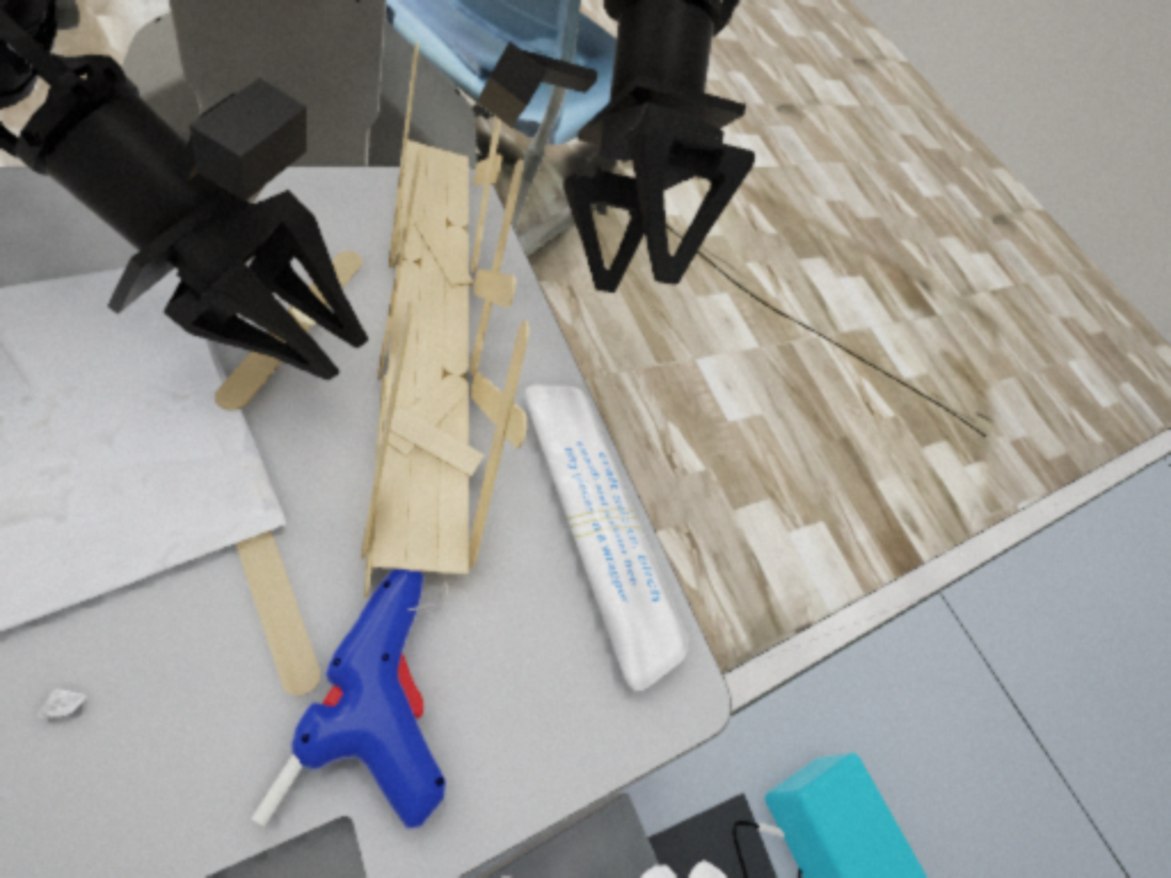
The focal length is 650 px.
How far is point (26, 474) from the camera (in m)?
0.343
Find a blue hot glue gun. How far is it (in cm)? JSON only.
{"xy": [367, 719], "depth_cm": 32.1}
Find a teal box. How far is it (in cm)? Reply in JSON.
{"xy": [826, 837], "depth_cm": 48.9}
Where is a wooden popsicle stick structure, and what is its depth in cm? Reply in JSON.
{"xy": [431, 264], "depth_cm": 49.5}
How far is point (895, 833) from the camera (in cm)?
50.8
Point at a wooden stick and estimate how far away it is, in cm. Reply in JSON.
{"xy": [275, 597], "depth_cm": 35.3}
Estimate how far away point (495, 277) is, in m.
0.420
